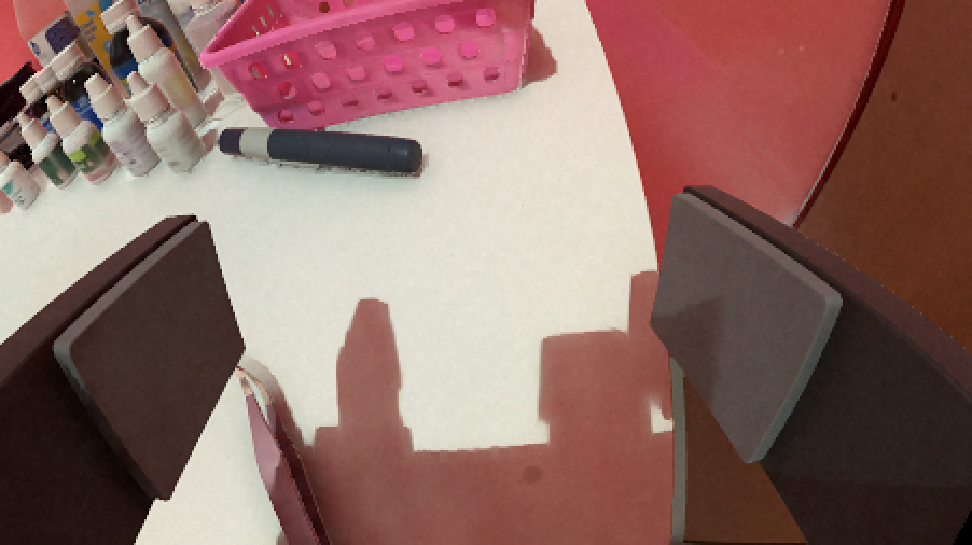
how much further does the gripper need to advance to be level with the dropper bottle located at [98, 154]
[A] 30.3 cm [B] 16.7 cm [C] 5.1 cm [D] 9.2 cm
[B]
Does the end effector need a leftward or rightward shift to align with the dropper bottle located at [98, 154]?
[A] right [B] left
[B]
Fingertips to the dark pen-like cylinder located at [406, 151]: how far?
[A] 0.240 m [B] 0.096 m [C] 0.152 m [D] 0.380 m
[B]
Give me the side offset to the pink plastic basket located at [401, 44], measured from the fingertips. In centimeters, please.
Left: 1.3 cm.
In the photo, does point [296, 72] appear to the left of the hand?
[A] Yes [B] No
[A]
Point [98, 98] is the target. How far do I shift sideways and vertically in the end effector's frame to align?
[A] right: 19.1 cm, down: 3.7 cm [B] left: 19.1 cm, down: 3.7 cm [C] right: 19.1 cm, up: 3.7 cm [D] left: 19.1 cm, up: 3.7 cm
[D]
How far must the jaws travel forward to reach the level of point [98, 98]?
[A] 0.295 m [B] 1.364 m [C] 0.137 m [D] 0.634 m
[C]
